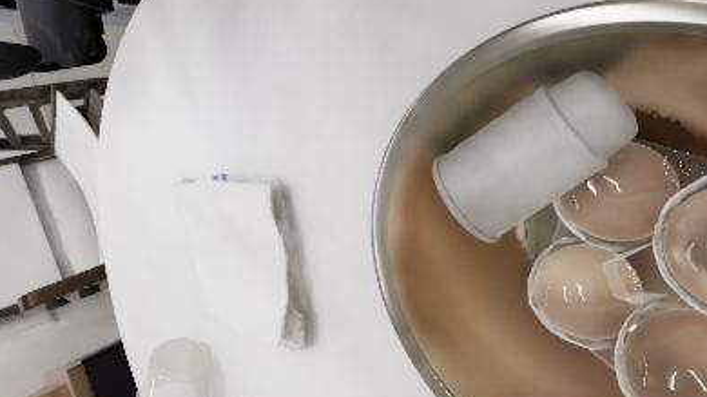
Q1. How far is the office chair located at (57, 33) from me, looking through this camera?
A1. Roughly 121.5 cm.

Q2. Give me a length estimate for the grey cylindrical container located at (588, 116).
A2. 7.1 cm or so.

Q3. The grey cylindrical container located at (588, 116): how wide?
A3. It measures about 3.7 cm.

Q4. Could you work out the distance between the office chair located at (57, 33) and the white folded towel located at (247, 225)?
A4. Approximately 122.9 cm.

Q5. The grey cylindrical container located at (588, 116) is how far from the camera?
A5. It's roughly 14.4 cm from the lens.

